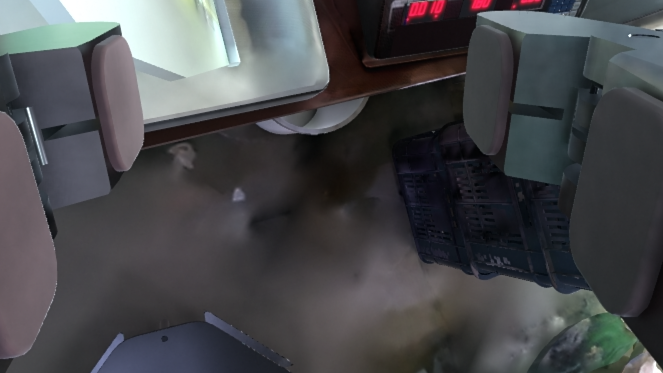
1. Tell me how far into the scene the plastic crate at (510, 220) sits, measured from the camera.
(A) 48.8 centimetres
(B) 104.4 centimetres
(B)
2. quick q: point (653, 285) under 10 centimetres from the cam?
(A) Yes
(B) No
(A)
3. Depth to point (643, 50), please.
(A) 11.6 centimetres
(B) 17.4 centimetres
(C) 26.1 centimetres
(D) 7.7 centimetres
(D)
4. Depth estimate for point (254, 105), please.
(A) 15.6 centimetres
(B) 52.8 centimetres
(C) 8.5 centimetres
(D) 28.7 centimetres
(B)
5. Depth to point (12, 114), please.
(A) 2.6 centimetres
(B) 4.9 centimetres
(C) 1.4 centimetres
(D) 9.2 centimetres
(D)
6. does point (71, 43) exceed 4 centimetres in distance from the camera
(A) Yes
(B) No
(A)
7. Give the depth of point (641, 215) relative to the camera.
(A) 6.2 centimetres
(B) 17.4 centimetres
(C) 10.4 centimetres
(A)
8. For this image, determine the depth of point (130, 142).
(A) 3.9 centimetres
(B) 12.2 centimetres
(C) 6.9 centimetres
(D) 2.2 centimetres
(B)
